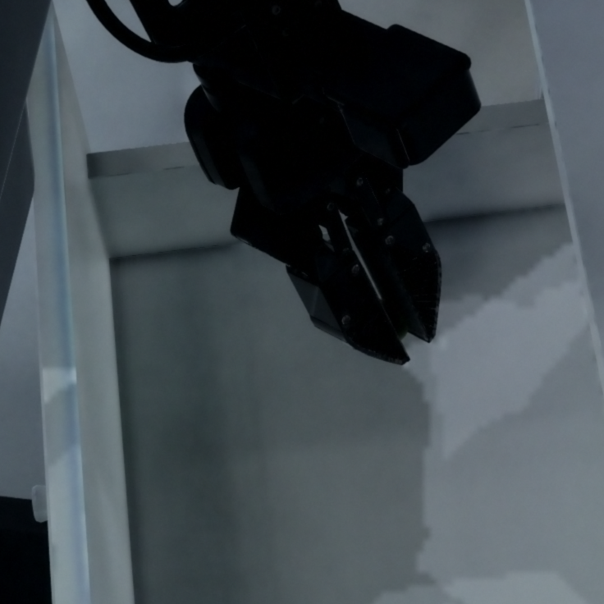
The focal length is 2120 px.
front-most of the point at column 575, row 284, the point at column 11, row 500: point at column 575, row 284
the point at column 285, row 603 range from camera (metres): 1.04
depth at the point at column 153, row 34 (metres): 0.92
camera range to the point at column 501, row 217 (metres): 1.13
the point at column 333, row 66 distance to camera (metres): 0.83
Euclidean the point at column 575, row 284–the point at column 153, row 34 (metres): 0.30
